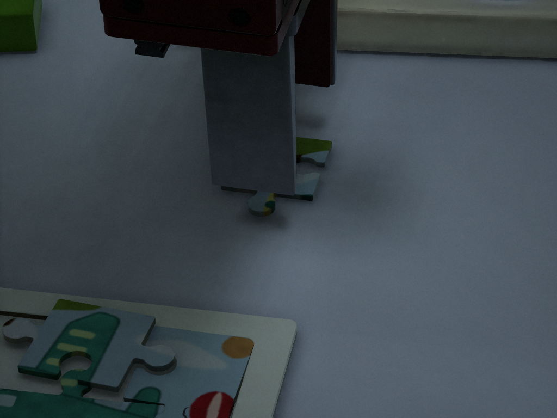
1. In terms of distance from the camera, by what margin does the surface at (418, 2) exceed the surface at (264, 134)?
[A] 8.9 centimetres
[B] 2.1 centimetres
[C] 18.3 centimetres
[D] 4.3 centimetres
A
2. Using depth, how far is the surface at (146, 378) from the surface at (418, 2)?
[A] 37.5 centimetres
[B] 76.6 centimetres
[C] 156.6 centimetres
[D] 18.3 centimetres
D
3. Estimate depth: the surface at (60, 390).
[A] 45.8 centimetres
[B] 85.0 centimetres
A
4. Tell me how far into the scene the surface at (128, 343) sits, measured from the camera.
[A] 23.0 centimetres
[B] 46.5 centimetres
B
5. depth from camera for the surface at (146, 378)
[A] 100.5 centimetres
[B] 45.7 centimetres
B
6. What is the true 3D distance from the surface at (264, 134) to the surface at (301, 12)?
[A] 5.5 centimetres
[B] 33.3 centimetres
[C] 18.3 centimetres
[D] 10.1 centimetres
A
